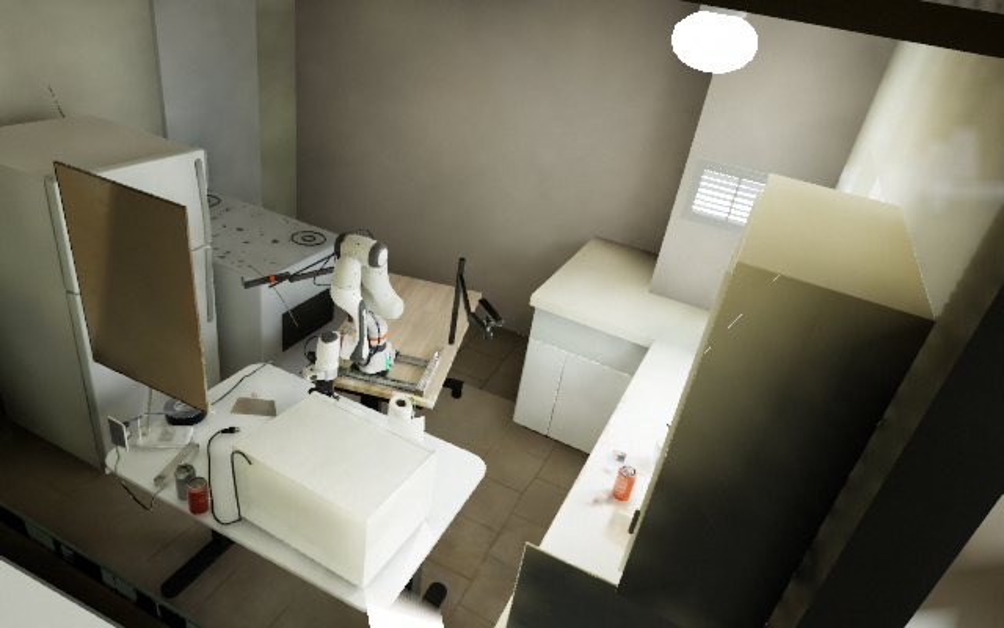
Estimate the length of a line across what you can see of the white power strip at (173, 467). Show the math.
Real size ≈ 20.7 cm
Edges: (157, 486), (196, 442)
Apparent size = √((196 − 157)² + (486 − 442)²) = 59 px
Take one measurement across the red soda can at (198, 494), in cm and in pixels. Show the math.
Real size ≈ 12.9 cm
Edges: (198, 476), (198, 514)
Apparent size = 514 − 476 = 38 px
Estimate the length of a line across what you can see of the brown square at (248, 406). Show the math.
Real size ≈ 17.0 cm
Edges: (233, 405), (275, 408)
Apparent size = √((275 − 233)² + (408 − 405)²) = 42 px
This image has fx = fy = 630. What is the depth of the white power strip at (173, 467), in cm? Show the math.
Depth = focal length × real size ÷ apparent size = 630 × 20.7 ÷ 59 = 221.0 cm
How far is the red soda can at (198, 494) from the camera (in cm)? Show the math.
Depth = focal length × real size ÷ apparent size = 630 × 12.9 ÷ 38 = 213.9 cm
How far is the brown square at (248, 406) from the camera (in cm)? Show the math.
Depth = focal length × real size ÷ apparent size = 630 × 17.0 ÷ 42 = 255.0 cm
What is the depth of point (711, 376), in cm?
114.6
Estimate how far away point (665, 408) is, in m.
2.715
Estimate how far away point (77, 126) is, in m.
3.010
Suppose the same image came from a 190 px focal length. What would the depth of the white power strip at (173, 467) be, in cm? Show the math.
Depth = focal length × real size ÷ apparent size = 190 × 20.7 ÷ 59 = 66.7 cm
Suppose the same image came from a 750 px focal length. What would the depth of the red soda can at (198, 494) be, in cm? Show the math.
Depth = focal length × real size ÷ apparent size = 750 × 12.9 ÷ 38 = 254.6 cm
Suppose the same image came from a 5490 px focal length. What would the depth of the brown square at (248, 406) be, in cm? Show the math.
Depth = focal length × real size ÷ apparent size = 5490 × 17.0 ÷ 42 = 2222.1 cm
